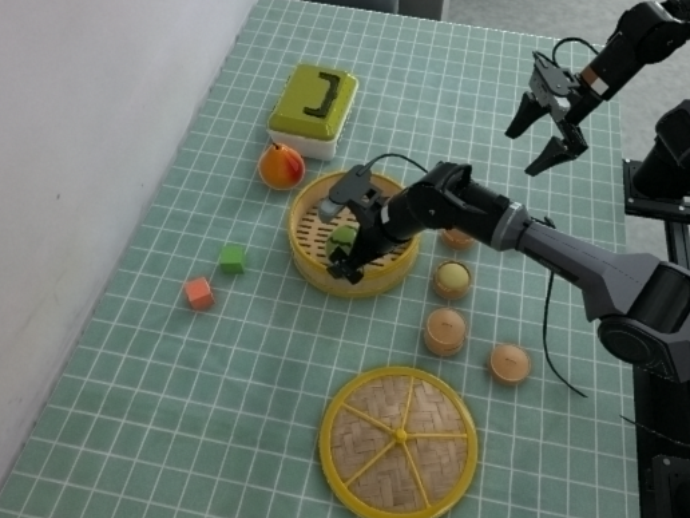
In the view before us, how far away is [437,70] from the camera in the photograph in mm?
1176

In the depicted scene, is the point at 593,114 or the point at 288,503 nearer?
the point at 288,503

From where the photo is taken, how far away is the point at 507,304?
85.0 centimetres

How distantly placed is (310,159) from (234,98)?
23.5cm

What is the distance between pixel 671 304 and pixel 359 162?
2.141 ft

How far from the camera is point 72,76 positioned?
0.748 meters

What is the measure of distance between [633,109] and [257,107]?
1.789 metres

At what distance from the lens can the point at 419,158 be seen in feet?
3.384

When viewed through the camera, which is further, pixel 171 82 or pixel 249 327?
pixel 171 82

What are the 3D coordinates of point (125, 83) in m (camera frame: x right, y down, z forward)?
(-0.338, -0.268, 0.865)

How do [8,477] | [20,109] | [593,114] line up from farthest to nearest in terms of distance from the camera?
[593,114] → [8,477] → [20,109]

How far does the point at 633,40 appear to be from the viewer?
68.9 cm

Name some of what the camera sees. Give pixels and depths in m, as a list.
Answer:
- green lidded storage box (316, 114): 0.983 m
- orange red pear (274, 169): 0.938 m

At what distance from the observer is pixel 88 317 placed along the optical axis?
2.828 feet

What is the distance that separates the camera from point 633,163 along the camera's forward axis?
3.416 ft

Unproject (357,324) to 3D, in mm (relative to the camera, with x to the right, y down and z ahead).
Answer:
(22, 106, 835)

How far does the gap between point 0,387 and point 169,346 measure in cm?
21.5

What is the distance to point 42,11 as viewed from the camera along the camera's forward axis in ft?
2.232
